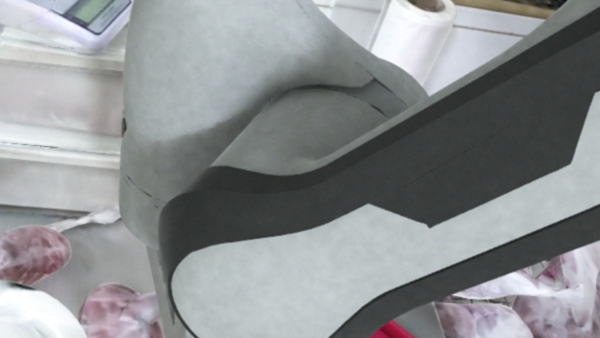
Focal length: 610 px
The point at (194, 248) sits 23 cm from the camera.
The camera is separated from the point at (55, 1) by 53 cm.
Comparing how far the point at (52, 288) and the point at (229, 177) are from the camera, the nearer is the point at (229, 177).
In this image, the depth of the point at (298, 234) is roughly 22 cm.
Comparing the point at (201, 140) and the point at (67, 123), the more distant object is the point at (67, 123).
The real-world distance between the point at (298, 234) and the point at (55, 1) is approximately 42 cm.
